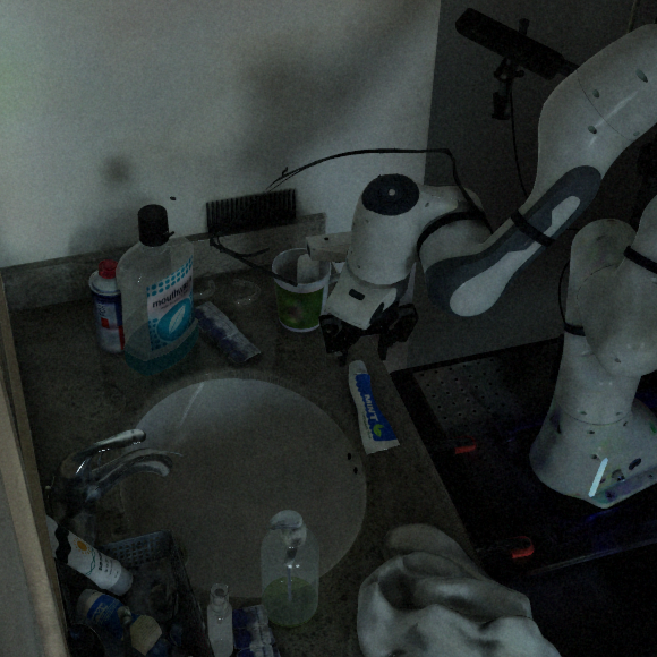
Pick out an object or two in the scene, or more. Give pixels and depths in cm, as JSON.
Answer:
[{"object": "faucet", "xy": [74, 520], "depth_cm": 162.8}, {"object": "clear soap pump bottle", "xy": [301, 573], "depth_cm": 145.5}, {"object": "mouthwash bottle", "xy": [151, 310], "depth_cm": 176.8}]

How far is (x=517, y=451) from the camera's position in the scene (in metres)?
1.890

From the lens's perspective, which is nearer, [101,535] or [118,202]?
[101,535]

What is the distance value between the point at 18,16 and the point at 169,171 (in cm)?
34.9

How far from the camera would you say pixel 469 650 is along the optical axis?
57.08 inches

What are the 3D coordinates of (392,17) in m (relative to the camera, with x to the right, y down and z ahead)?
(0.097, -0.472, 1.833)

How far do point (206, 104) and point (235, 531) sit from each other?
649 millimetres

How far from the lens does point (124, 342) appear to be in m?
1.880

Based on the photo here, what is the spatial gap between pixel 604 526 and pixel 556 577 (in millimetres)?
107

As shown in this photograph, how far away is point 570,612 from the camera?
5.541ft

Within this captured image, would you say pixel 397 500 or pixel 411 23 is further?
pixel 411 23

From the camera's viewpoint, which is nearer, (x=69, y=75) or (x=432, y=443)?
(x=69, y=75)

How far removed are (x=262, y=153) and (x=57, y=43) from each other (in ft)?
1.244

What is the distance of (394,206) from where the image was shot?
1.485 meters

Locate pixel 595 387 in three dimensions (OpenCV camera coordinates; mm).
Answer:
(365, 81, 1650)

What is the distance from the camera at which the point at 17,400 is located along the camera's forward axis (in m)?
1.615

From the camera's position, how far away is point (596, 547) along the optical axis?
175.6 cm

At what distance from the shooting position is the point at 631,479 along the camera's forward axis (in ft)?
5.877
